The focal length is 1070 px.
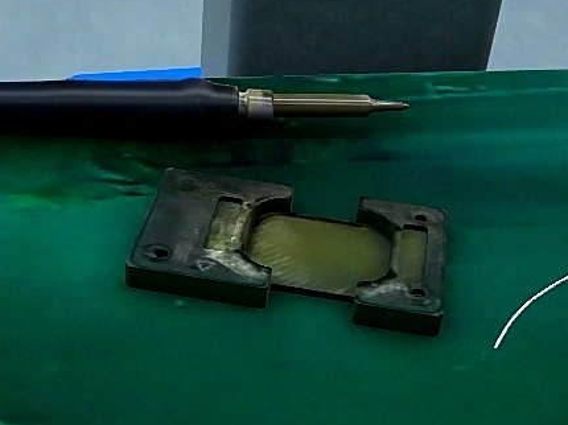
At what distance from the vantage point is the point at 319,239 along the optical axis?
339 mm

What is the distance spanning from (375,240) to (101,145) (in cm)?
10.7

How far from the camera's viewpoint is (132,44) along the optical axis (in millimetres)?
2110

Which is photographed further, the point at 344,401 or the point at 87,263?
the point at 87,263

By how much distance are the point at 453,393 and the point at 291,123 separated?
0.475ft

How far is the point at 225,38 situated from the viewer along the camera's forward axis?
0.473 meters

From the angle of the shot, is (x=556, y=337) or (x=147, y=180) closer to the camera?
(x=556, y=337)

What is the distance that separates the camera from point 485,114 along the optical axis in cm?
42.0

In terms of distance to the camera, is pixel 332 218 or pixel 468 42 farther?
pixel 468 42

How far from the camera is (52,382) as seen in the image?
281 mm

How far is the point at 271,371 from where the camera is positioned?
0.292 m

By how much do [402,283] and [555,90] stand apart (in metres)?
0.161

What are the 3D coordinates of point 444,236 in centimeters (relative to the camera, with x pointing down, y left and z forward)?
(0.8, -5.0, 33.6)

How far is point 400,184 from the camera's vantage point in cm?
37.5

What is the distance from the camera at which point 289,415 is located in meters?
0.279

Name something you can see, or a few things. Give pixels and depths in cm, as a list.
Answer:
- black soldering iron [62,103]: 37.4 cm
- dark grey jig [396,292]: 31.2 cm

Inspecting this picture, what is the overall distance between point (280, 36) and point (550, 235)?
157mm

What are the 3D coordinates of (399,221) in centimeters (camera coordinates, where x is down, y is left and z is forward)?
(0.3, -3.6, 34.1)
